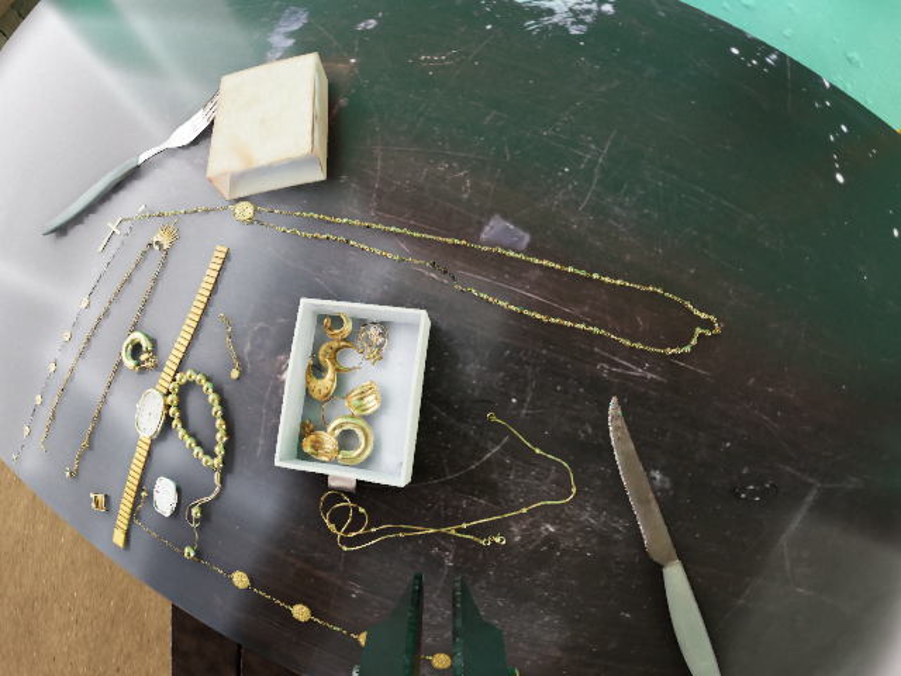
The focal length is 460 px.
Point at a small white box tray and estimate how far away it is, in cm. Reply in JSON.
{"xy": [400, 372], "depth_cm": 23.7}
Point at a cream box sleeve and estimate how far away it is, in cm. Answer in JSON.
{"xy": [290, 145], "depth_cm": 23.5}
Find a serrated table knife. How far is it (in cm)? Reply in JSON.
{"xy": [680, 606], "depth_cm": 20.1}
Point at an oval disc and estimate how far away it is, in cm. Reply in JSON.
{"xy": [168, 490], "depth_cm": 22.5}
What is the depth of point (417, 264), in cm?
25.1
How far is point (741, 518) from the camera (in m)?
0.218
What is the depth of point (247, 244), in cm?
25.6
